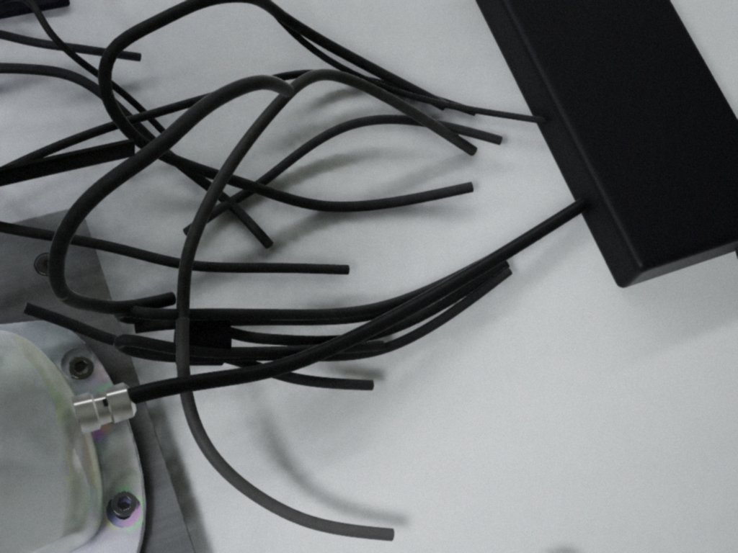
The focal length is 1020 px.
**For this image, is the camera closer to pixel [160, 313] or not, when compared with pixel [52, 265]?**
no

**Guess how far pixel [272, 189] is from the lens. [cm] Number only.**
59.0

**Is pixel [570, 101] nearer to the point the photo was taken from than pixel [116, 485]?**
no

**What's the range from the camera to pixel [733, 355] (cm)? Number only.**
63.5

